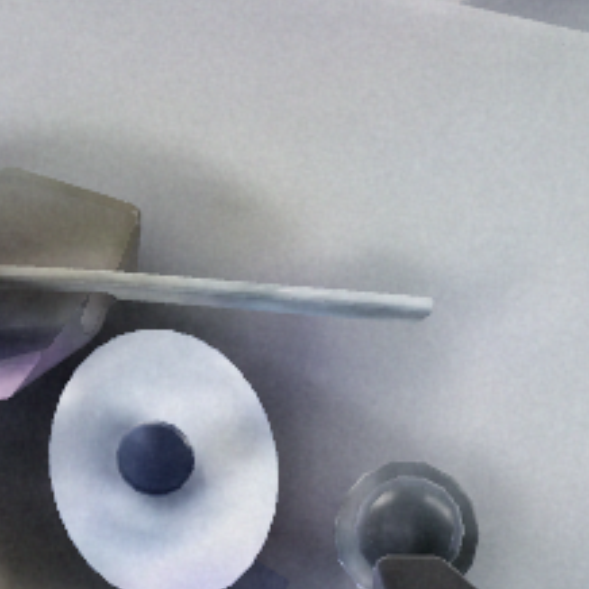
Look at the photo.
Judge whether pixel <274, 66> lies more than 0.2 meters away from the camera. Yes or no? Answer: No
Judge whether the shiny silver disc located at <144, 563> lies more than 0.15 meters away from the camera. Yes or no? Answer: No
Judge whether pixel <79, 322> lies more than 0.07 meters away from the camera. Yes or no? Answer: Yes
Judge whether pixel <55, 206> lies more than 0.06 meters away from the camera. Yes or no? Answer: Yes
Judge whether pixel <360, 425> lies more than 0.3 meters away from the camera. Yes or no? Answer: No
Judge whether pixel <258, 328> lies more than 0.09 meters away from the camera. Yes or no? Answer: Yes
